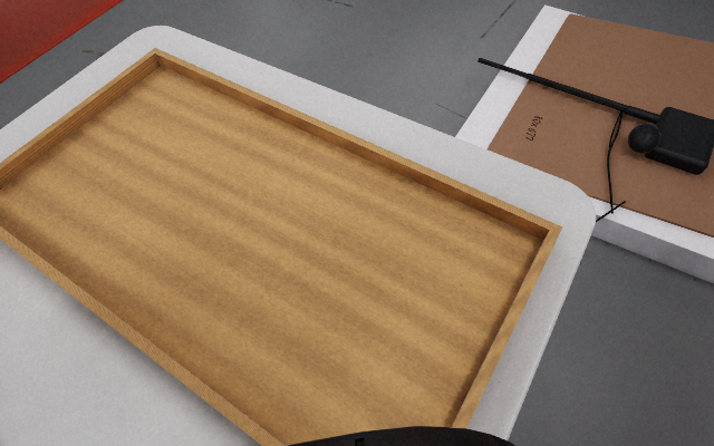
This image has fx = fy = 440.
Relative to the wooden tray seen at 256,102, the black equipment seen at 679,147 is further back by 29.2 in.
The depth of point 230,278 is 14.7 in.
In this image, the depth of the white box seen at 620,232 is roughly 46.9 in.
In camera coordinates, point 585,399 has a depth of 40.6 in.
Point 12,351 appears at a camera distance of 14.1 in.
